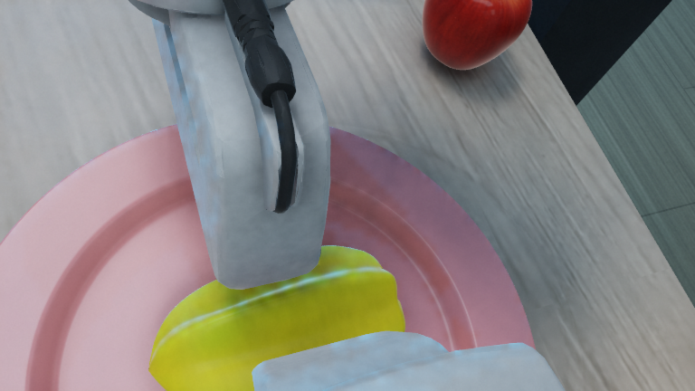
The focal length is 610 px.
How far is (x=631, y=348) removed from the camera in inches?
15.04

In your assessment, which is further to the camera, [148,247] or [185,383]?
[148,247]

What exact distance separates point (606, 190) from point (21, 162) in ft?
1.270

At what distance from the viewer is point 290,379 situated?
0.476ft

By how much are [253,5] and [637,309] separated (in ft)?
1.123

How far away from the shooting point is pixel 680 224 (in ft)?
4.429

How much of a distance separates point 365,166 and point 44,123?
20.0 centimetres

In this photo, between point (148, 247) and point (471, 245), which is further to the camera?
point (471, 245)

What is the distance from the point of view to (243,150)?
0.163m

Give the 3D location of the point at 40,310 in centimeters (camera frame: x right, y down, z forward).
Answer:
(-12.4, 4.7, 24.5)

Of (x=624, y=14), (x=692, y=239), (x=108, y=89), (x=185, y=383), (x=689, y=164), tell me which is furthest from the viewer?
(x=689, y=164)

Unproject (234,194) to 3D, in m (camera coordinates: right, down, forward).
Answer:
(-0.031, 0.000, 0.169)

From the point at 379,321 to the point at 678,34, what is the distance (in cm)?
178.1

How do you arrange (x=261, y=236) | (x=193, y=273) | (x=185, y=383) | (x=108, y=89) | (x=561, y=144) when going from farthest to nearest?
(x=561, y=144) > (x=108, y=89) > (x=193, y=273) > (x=185, y=383) > (x=261, y=236)

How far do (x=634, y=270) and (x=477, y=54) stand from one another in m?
0.182

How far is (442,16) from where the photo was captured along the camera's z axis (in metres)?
0.414

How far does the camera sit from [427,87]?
17.69 inches

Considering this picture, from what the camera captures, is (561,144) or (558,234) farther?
(561,144)

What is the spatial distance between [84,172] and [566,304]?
293mm

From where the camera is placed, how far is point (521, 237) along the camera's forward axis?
0.403m

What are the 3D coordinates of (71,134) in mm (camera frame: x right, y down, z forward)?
(-165, -37, 364)

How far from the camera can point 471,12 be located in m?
0.402

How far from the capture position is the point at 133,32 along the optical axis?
16.20 inches
